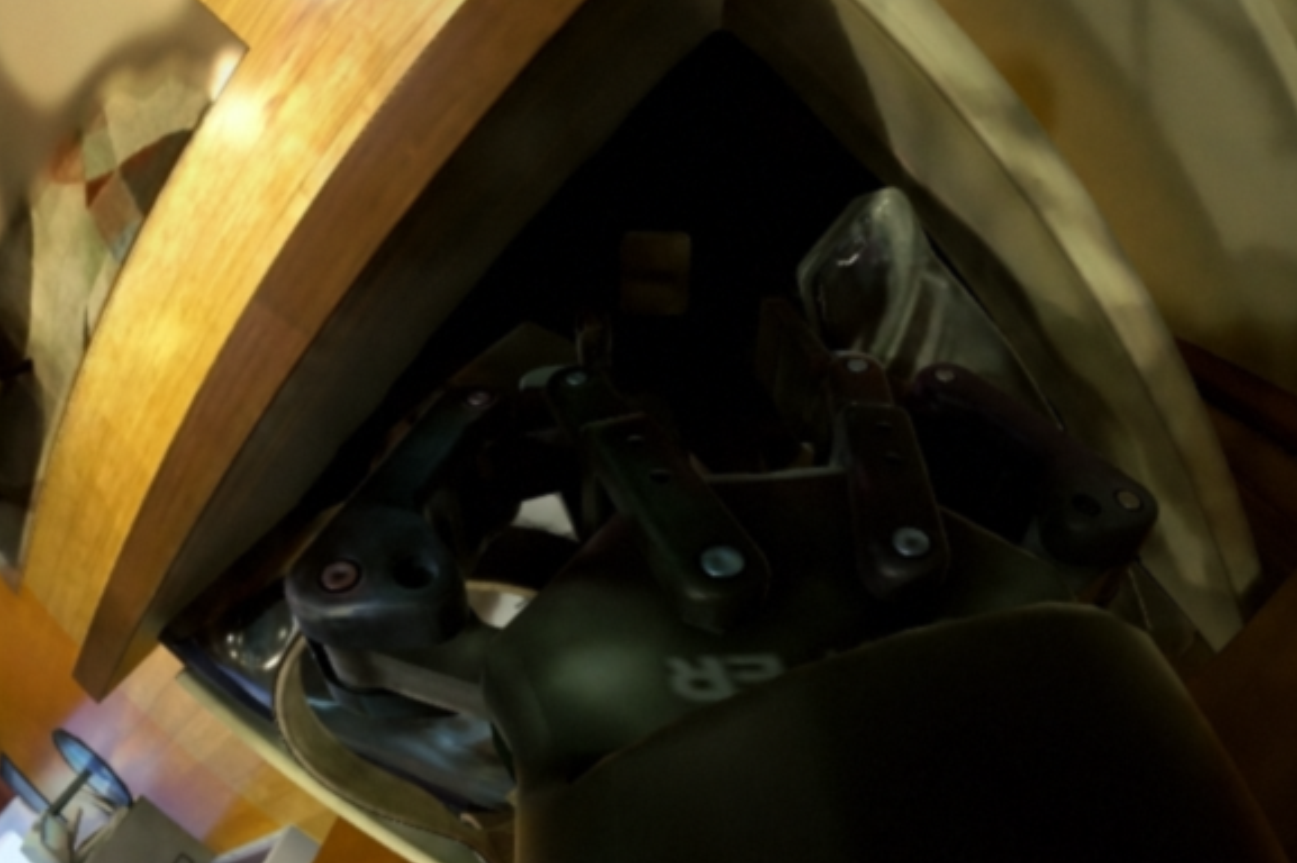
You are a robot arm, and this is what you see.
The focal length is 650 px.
* **the small block at x=659, y=268 est. width:** 2.2 cm
* **the small block at x=659, y=268 z distance from camera:** 20.5 cm
* **the belt at x=329, y=767 observed depth:** 14.5 cm
